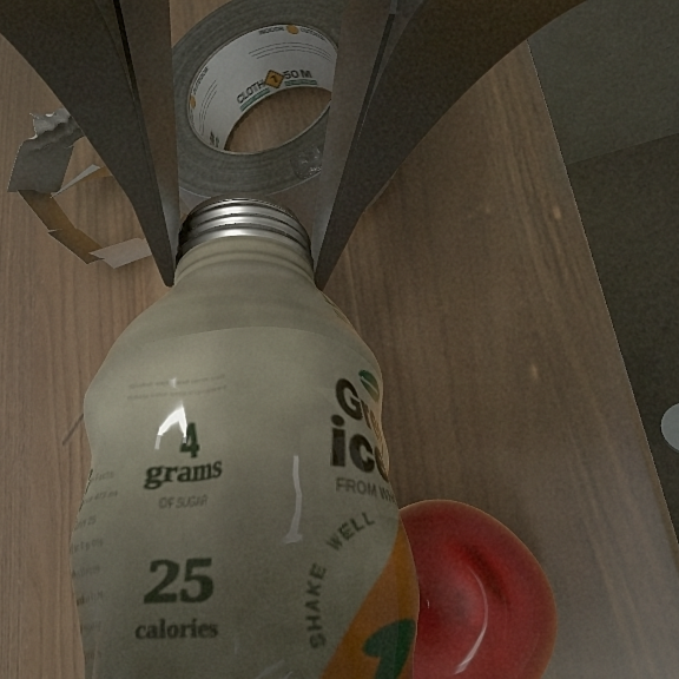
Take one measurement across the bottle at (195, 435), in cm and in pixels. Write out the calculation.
Real size ~ 6.1 cm
Opposite edges: (87, 435), (382, 435)
Apparent size = 382 - 87 = 295 px
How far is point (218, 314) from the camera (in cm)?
14.8
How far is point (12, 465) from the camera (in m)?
0.42
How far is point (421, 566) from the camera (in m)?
0.25
